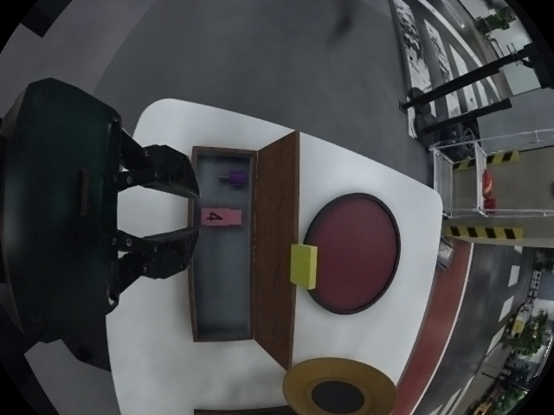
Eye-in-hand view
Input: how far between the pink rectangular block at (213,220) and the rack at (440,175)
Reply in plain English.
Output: Best guess: 195.0 cm.
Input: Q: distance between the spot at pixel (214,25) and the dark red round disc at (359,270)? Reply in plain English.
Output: Close to 153.8 cm.
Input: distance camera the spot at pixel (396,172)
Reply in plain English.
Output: Its depth is about 35.6 cm.
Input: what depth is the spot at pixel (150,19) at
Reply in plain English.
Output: Somewhere near 87.3 cm.
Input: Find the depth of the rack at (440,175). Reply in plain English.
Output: 149.1 cm or so.
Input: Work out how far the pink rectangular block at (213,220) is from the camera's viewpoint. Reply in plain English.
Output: 24.2 cm from the camera.
